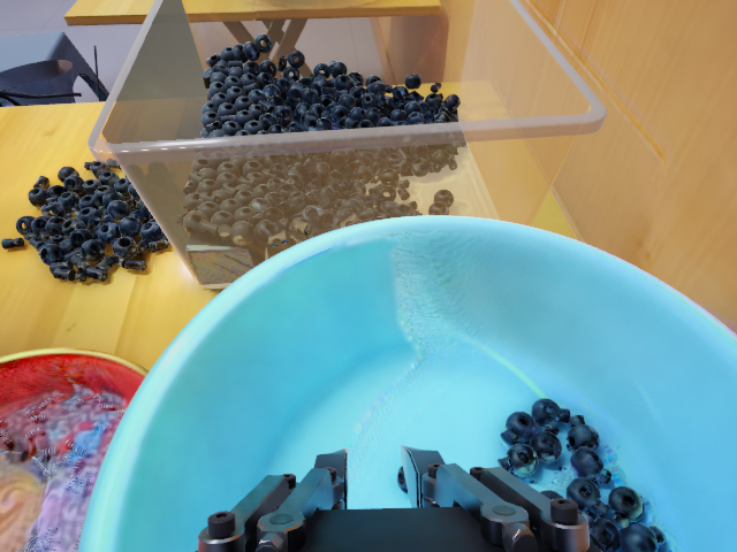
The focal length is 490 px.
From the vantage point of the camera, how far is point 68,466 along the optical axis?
288 mm

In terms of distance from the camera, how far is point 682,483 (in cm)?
25.4

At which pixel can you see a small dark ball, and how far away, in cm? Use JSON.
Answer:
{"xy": [585, 466], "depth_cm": 27.5}

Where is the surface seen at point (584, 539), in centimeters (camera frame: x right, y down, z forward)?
(4.7, 5.8, 10.7)

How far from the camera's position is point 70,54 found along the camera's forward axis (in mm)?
1198

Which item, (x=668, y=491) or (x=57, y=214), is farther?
(x=57, y=214)

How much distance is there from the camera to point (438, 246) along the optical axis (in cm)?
30.0

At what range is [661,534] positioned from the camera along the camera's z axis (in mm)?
250

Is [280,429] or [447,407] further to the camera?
[447,407]

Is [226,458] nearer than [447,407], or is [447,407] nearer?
[226,458]

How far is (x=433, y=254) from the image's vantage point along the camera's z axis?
11.89 inches

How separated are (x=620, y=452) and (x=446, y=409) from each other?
10.3 centimetres

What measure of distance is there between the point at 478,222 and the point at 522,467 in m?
0.143

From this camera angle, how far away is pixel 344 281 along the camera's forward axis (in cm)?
29.8

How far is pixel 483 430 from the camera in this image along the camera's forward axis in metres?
0.306

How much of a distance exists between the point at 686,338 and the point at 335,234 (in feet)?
0.643

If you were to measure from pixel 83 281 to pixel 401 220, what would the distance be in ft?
0.878

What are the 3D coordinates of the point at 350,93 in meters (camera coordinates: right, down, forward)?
(-0.018, -0.189, 0.507)
